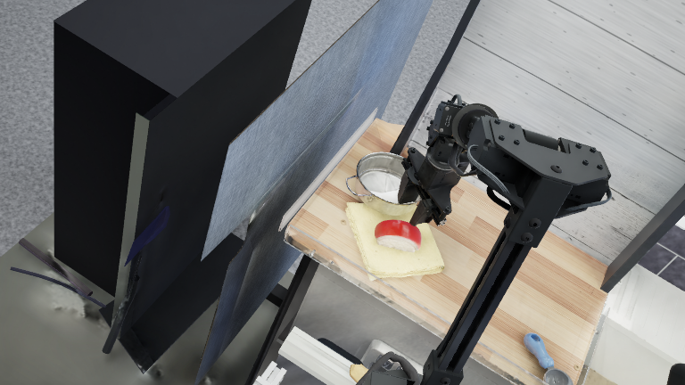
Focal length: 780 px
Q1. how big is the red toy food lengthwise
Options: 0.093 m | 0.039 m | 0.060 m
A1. 0.060 m

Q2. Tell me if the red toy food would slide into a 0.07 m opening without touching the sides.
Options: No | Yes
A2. Yes

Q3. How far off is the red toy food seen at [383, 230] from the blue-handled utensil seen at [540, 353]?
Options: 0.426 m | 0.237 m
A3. 0.237 m

